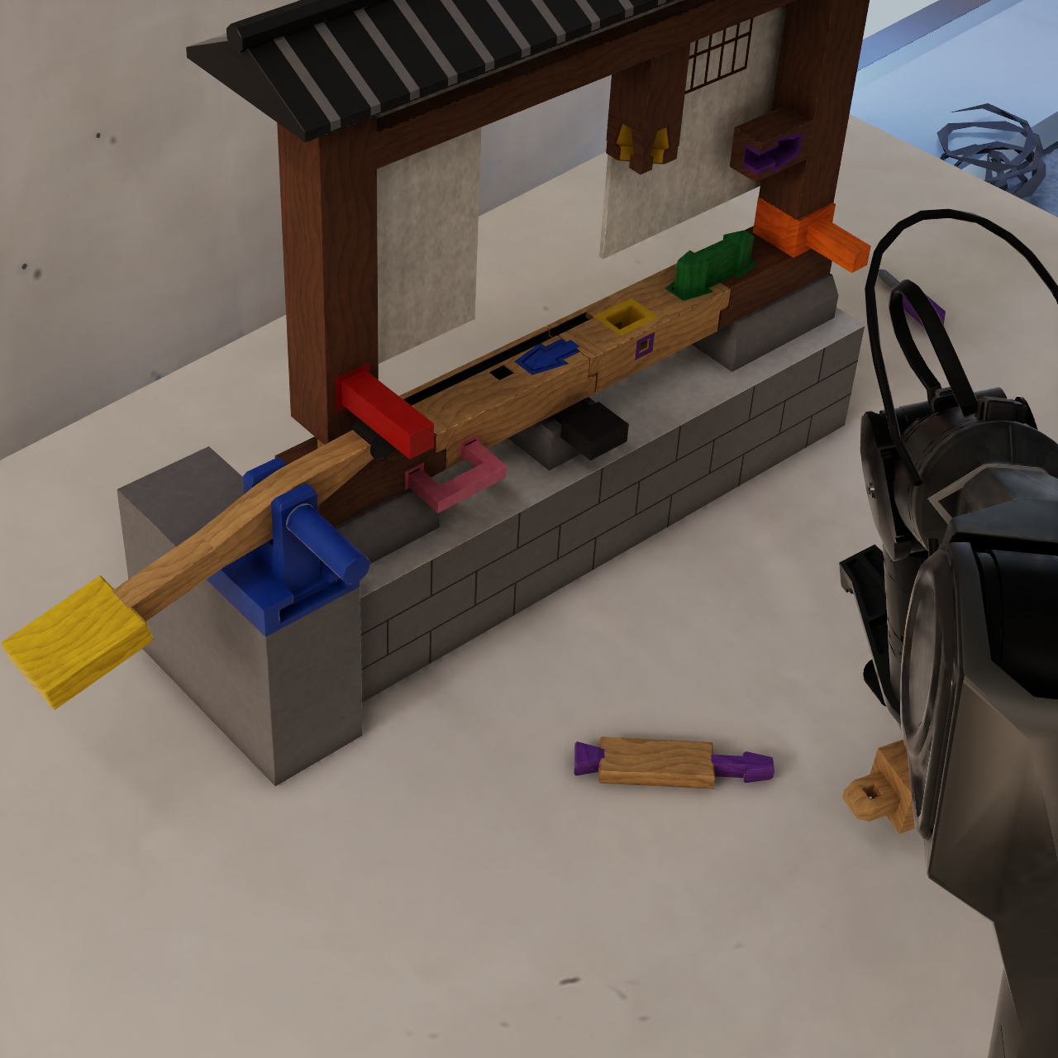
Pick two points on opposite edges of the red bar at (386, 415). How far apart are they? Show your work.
True size ≈ 1.9 cm
Edges: (374, 430), (401, 397)
Size in pixels = √((401 - 374)² + (430 - 397)²) = 43 px
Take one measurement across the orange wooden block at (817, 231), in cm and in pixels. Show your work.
True size ≈ 6.7 cm
Edges: (755, 215), (867, 244)
Size in pixels = √((867 - 755)² + (244 - 215)²) = 116 px
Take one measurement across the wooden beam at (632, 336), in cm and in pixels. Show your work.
True size ≈ 4.4 cm
Edges: (610, 294), (647, 366)
Size in pixels = √((647 - 610)² + (366 - 294)²) = 81 px
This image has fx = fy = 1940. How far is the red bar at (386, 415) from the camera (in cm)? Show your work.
Depth = focal length × true size / size in pixels = 1940 × 1.9 / 43 = 85.7 cm
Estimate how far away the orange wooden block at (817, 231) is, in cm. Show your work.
Depth = focal length × true size / size in pixels = 1940 × 6.7 / 116 = 112.1 cm
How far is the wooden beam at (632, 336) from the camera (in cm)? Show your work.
Depth = focal length × true size / size in pixels = 1940 × 4.4 / 81 = 105.4 cm
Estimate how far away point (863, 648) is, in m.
1.045
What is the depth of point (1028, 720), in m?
0.470
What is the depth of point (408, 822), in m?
0.943
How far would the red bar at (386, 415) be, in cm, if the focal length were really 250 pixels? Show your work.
Depth = focal length × true size / size in pixels = 250 × 1.9 / 43 = 11.0 cm
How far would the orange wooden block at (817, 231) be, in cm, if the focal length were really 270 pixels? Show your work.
Depth = focal length × true size / size in pixels = 270 × 6.7 / 116 = 15.6 cm
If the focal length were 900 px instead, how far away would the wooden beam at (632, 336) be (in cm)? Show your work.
Depth = focal length × true size / size in pixels = 900 × 4.4 / 81 = 48.9 cm
